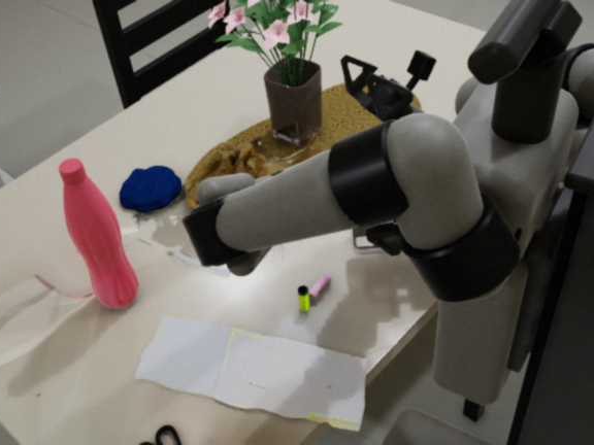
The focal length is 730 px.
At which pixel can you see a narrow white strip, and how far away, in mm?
[221, 270], 1292 mm

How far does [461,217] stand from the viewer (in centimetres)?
65.2

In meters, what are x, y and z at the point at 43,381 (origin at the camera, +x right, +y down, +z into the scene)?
(-0.405, 0.255, 1.155)

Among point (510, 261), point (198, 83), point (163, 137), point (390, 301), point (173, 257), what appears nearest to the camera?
point (510, 261)

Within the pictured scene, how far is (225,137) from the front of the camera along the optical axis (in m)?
1.562

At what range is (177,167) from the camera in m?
1.504

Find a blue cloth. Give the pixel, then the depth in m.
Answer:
[137,191], 1.414 m

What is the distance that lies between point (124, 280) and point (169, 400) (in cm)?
22.0

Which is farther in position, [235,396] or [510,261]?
[235,396]

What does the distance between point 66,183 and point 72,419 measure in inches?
14.17

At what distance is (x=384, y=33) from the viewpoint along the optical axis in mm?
1804

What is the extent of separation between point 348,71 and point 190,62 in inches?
34.10

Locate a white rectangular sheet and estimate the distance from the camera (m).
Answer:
(206, 368), 1.149 m

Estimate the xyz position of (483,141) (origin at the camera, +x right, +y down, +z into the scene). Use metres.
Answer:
(0.189, -0.082, 0.754)

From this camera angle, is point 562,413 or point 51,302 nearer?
point 562,413

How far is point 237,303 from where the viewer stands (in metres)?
1.240

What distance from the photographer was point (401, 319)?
1.193 meters

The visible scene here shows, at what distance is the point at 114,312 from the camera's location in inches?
48.99

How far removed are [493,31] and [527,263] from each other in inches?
10.85

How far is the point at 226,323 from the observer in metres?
1.211

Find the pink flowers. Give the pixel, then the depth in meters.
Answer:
(299, 15), 1.292 meters

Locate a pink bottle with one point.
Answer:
(85, 217)
